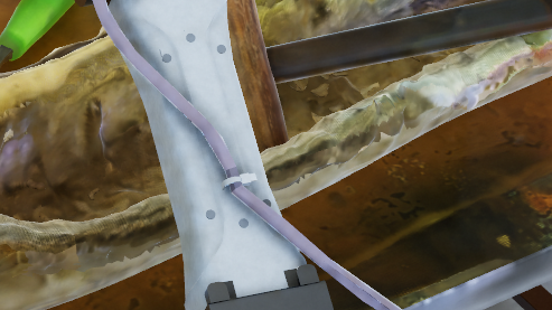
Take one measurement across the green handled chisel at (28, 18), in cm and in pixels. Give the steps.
Real size ≈ 2.8 cm
Endpoints: (15, 10), (48, 30)
Size in pixels = √((48 - 15)² + (30 - 10)²) = 39 px
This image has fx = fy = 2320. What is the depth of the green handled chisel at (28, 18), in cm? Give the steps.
Distance from the camera = focal length × real size / size in pixels = 2320 × 2.8 / 39 = 166.6 cm
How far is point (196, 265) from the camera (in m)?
1.246
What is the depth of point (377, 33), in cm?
151.5
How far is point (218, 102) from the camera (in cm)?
127.9
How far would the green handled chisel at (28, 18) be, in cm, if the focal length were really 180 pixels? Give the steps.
Distance from the camera = focal length × real size / size in pixels = 180 × 2.8 / 39 = 12.9 cm
